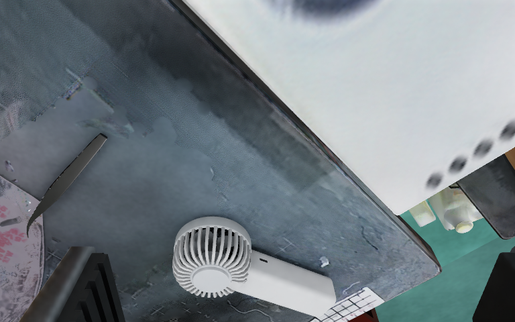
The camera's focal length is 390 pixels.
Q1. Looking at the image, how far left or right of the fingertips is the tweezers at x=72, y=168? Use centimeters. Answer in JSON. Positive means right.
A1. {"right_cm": -13.5}

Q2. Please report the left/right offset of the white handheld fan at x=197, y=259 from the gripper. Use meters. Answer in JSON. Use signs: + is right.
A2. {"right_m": -0.052}

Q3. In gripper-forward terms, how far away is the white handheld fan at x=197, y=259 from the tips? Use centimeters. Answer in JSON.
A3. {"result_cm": 13.8}

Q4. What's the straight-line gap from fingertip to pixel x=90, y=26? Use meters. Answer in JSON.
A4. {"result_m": 0.190}

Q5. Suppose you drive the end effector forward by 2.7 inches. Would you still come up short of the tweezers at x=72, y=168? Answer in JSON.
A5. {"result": true}

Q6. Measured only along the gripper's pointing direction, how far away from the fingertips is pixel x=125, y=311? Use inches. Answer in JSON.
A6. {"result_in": 7.0}

